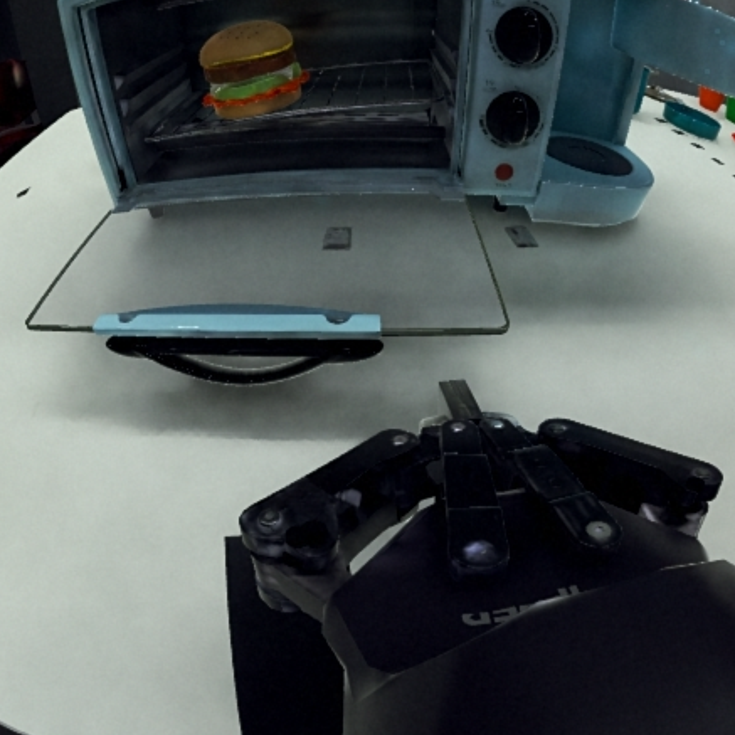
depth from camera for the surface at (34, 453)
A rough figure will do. 18 centimetres
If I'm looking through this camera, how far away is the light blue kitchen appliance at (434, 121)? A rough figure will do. 33 centimetres
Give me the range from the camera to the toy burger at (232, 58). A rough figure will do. 21 centimetres
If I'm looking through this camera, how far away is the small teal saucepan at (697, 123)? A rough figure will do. 46 centimetres
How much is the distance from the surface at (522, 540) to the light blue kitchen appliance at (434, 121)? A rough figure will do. 36 centimetres
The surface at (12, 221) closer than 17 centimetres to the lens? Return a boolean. False
